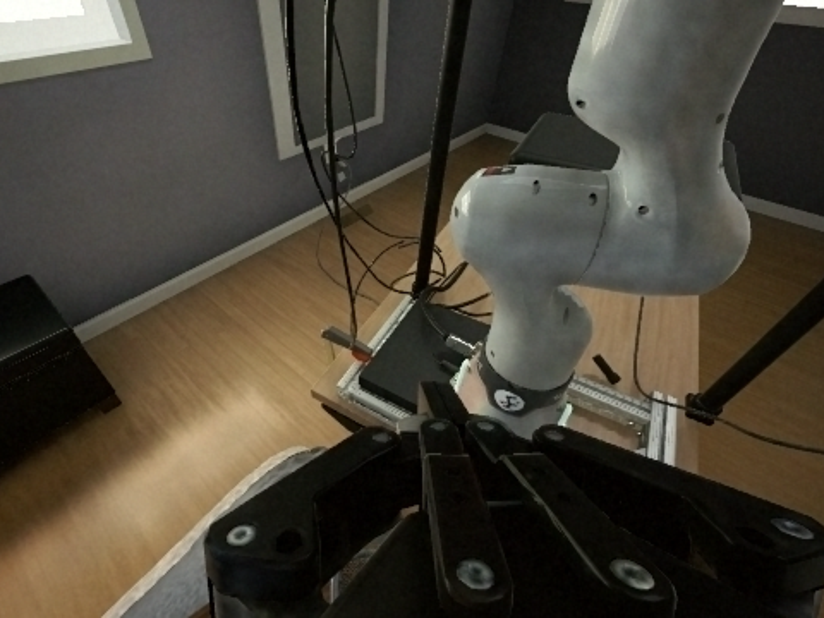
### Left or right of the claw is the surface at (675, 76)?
right

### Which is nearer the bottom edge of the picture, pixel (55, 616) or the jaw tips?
Pixel (55, 616).

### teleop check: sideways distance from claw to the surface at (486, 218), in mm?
right 87

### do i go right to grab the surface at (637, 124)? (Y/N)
Y.

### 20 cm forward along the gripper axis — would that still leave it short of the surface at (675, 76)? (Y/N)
N.

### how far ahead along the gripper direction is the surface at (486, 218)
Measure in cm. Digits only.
21.5

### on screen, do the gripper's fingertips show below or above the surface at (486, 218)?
Below.

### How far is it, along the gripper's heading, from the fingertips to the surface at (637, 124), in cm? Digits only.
14.0

